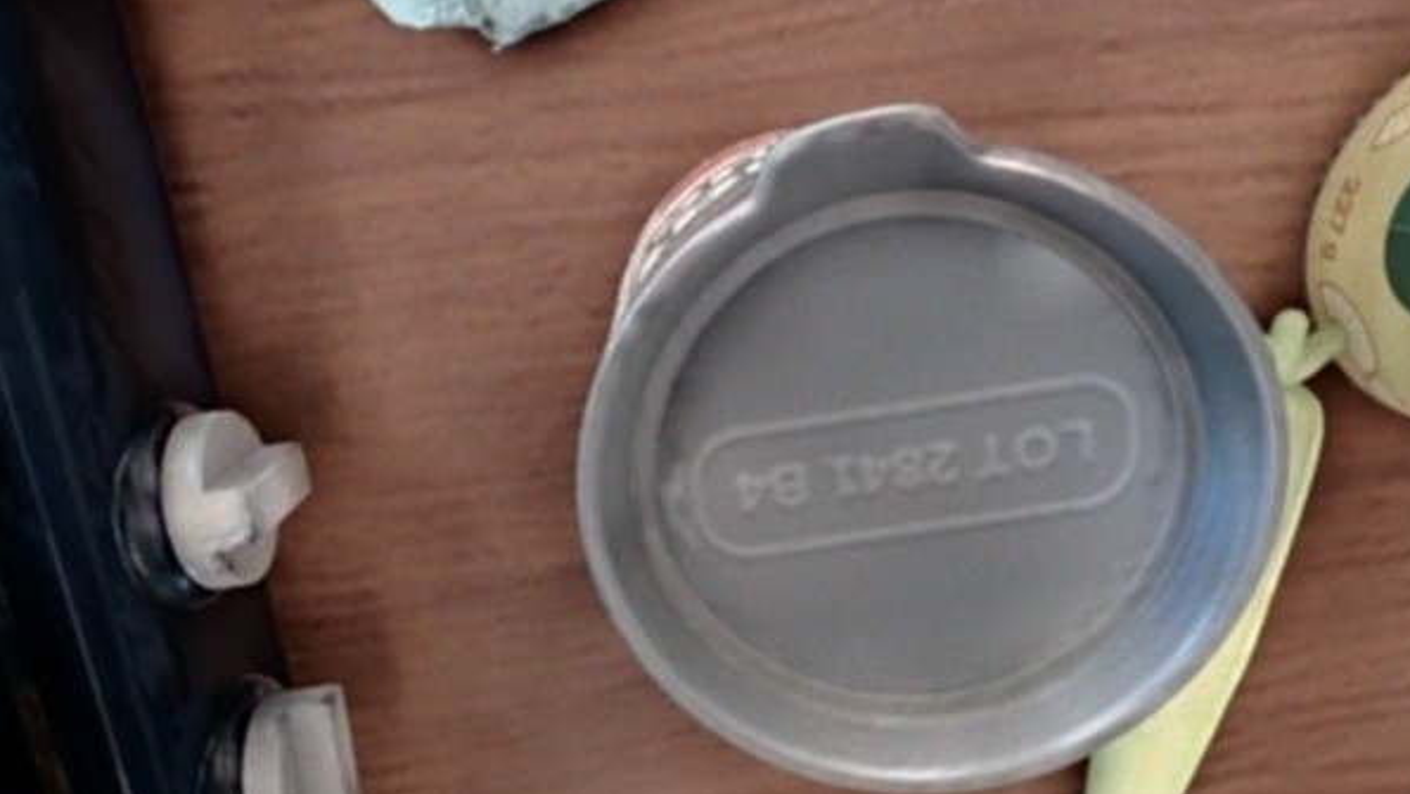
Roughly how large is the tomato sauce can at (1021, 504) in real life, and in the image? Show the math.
Actual size: about 6.7 cm
Edge pixels: (611, 336), (1250, 598)
Size in pixels = sqrt((1250 - 611)^2 + (598 - 336)^2) = 691 px
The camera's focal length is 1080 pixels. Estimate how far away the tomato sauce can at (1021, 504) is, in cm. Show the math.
Distance from the camera = focal length * actual size / size in pixels = 1080 * 6.7 / 691 = 10.5 cm
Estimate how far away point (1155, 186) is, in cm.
17.6
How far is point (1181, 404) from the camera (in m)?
0.106
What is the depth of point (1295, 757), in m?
0.203
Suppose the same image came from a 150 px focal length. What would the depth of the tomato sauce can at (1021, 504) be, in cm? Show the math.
Distance from the camera = focal length * actual size / size in pixels = 150 * 6.7 / 691 = 1.5 cm
